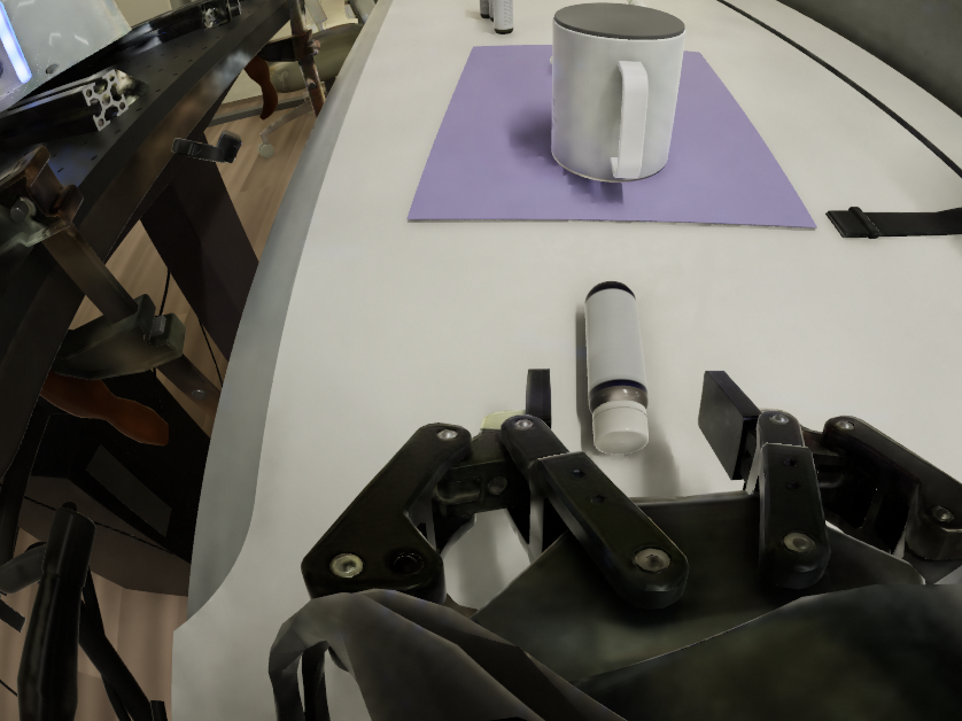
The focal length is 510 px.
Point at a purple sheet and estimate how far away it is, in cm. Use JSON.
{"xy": [465, 163], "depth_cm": 34.2}
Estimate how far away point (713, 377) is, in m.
0.16
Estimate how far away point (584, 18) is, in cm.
27.7
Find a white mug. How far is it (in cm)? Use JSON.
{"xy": [637, 47], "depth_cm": 25.9}
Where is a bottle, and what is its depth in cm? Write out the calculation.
Location: (608, 301)
Opposite edges: (586, 348), (641, 343)
Apparent size = √((641 − 586)² + (348 − 343)²) = 55 px
Actual size ≈ 2.3 cm
Distance from the camera = focal length × actual size / apparent size = 510 × 2.3 / 55 = 21.3 cm
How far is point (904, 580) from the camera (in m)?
0.06
